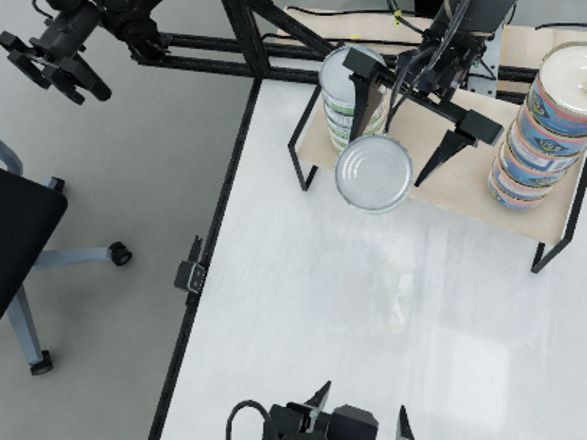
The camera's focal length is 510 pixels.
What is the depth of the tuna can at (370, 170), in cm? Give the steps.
Actual size ~ 8.8 cm
Opposite edges: (346, 146), (403, 202)
Size in pixels = sqrt((403 - 346)**2 + (202 - 146)**2) = 80 px
Depth = focal length * actual size / size in pixels = 510 * 8.8 / 80 = 56.1 cm
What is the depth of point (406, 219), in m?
0.871
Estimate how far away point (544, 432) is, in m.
0.728
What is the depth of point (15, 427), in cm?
161.0
